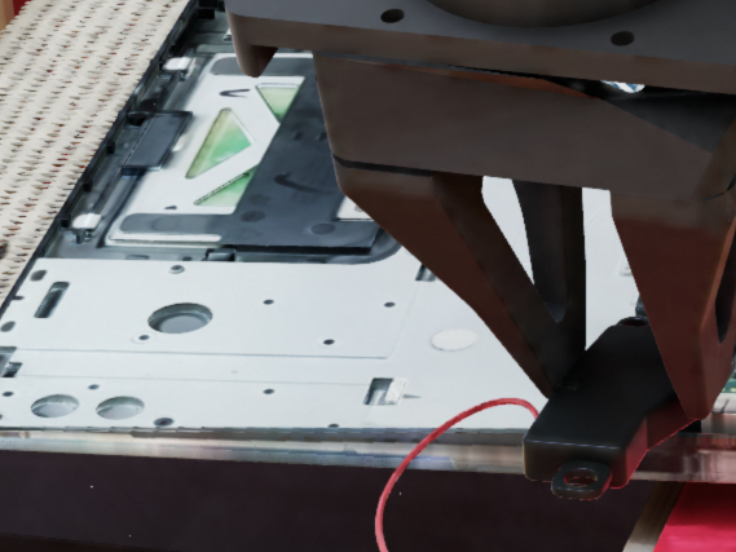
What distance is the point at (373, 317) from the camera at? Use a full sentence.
The image puts the point at (373, 317) at a depth of 0.834 m.

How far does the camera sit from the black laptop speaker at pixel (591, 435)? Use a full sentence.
The camera is separated from the black laptop speaker at pixel (591, 435) by 0.681 m.

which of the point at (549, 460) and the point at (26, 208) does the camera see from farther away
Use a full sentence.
In this photo, of the point at (549, 460) and the point at (26, 208), the more distant one is the point at (26, 208).

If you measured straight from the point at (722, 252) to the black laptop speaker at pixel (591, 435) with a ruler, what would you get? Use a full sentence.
In the real scene, the point at (722, 252) and the black laptop speaker at pixel (591, 435) are separated by 0.060 m, point to point.

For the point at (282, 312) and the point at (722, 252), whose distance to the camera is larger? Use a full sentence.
Between the point at (282, 312) and the point at (722, 252), the greater distance from the camera belongs to the point at (282, 312).

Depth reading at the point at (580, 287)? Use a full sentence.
From the viewpoint of this photo, the point at (580, 287) is 0.704 m away.

